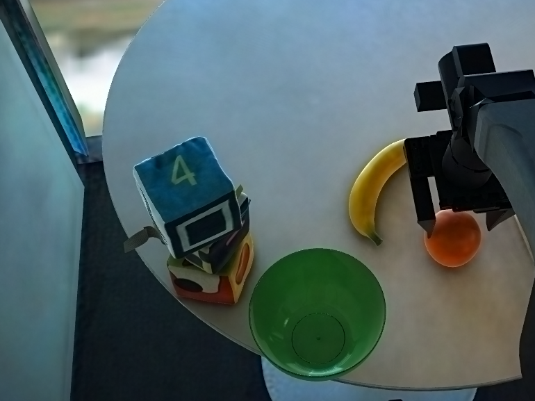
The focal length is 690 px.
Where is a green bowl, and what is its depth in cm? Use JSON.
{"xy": [331, 315], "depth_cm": 85.5}
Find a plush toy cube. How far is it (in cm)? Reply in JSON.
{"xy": [178, 209], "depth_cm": 67.1}
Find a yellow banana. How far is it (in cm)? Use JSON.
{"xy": [394, 153], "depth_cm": 96.9}
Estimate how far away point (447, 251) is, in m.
0.859
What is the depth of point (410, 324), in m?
0.854
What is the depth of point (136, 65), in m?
1.114
